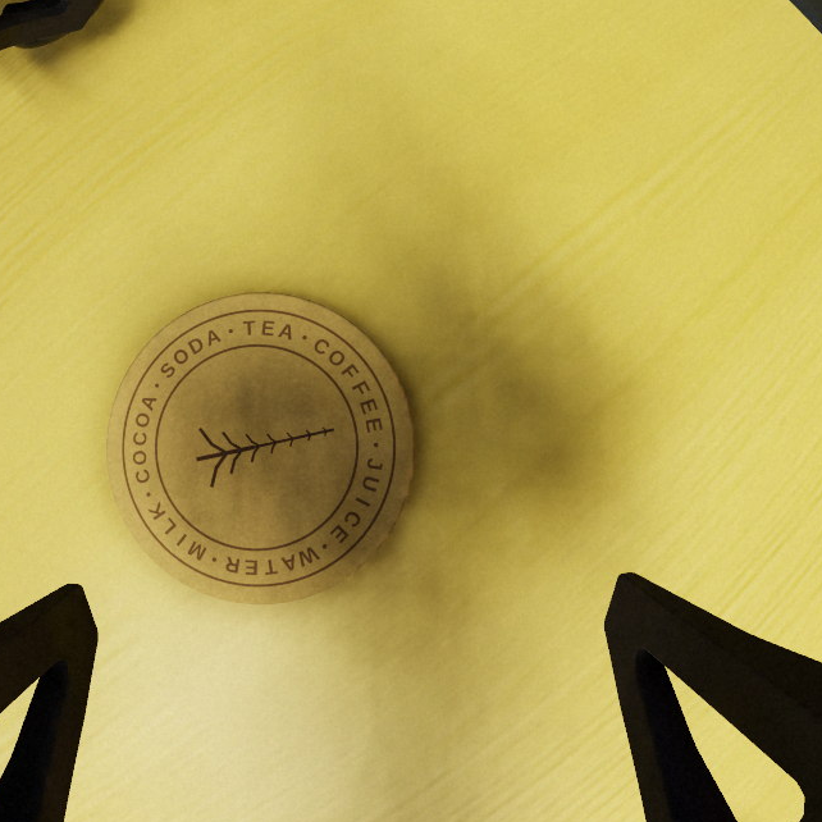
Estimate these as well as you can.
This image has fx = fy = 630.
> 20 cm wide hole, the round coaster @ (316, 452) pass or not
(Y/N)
Y
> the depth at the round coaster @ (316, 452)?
0.188 m
